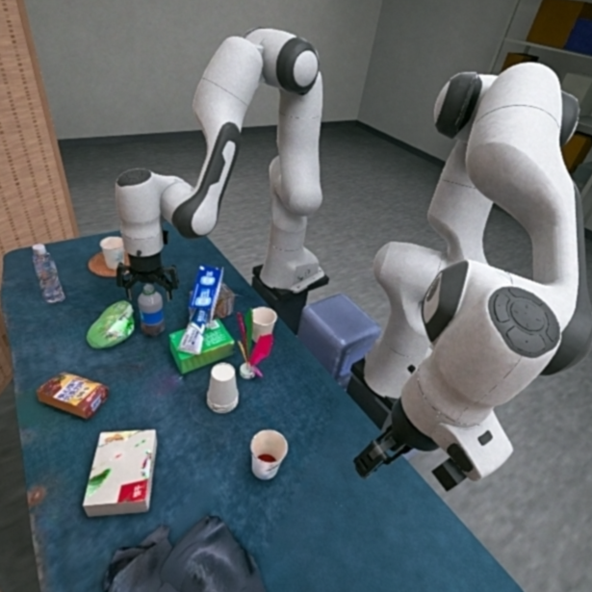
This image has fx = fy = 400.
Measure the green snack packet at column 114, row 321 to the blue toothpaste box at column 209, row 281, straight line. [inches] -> 10.6 in
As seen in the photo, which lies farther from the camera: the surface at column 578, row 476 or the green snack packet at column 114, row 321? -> the surface at column 578, row 476
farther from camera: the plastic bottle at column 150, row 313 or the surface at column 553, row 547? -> the surface at column 553, row 547
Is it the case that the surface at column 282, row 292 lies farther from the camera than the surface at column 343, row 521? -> yes
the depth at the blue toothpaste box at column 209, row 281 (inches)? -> 45.1 in
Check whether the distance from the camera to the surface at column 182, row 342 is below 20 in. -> no
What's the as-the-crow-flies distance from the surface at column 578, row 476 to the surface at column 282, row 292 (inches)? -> 62.9 in
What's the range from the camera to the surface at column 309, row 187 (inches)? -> 41.4 in
